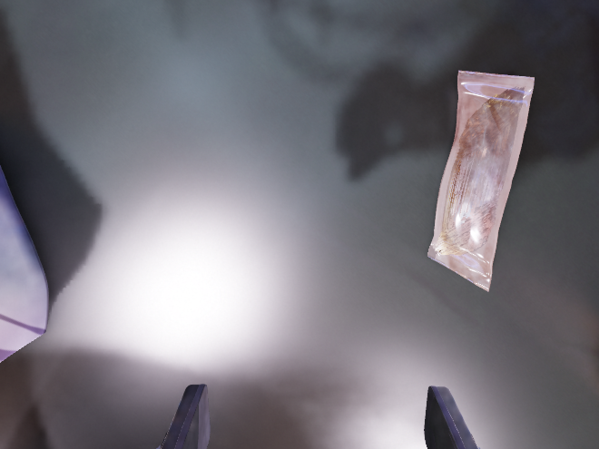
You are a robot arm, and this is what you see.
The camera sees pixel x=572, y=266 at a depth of 29.8 centimetres.
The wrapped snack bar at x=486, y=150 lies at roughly 26.7 centimetres from the camera.
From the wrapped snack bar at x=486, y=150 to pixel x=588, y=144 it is 7.1 centimetres.
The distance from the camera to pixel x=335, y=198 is 29.7 centimetres.
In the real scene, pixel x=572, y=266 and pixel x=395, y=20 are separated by 19.5 centimetres, point to point.
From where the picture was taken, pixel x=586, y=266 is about 29.7 centimetres away.
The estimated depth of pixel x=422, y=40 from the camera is 27.3 centimetres.
